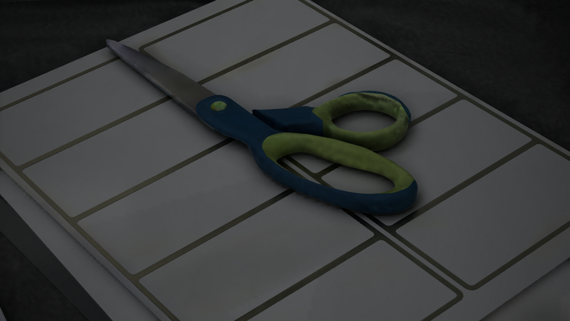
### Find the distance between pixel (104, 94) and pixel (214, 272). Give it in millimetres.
152mm

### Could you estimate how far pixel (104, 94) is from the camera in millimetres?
614mm

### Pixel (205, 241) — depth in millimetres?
521mm

